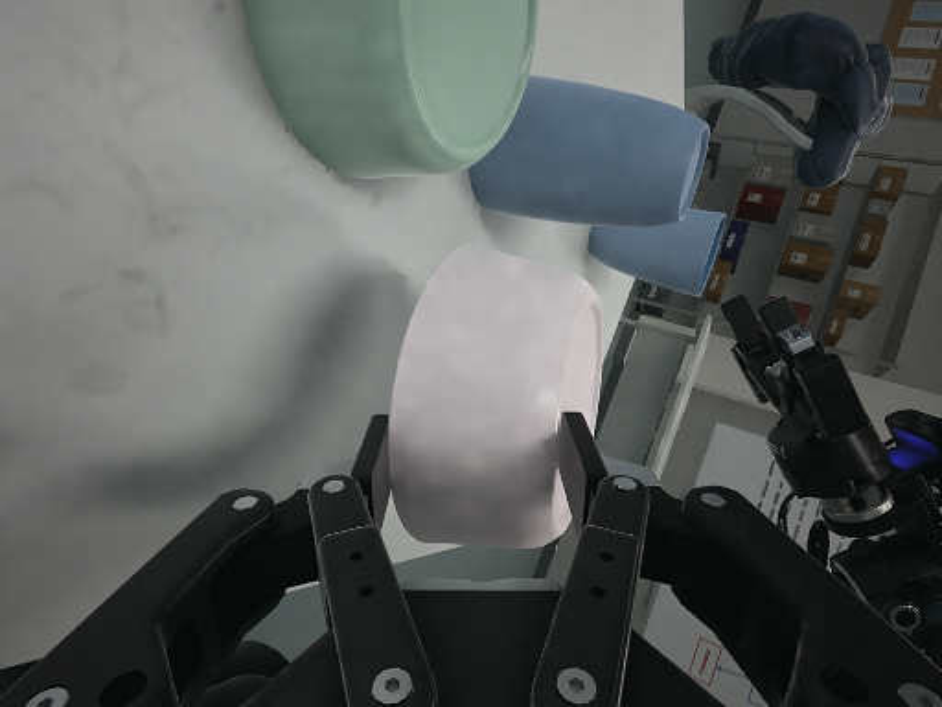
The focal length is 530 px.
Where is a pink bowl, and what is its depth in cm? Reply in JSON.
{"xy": [514, 348], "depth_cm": 15.6}
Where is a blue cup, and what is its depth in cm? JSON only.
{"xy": [563, 124], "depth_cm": 26.0}
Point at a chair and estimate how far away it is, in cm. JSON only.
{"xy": [861, 72], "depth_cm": 93.9}
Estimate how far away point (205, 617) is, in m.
0.102
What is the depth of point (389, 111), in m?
0.163
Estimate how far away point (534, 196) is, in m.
0.281
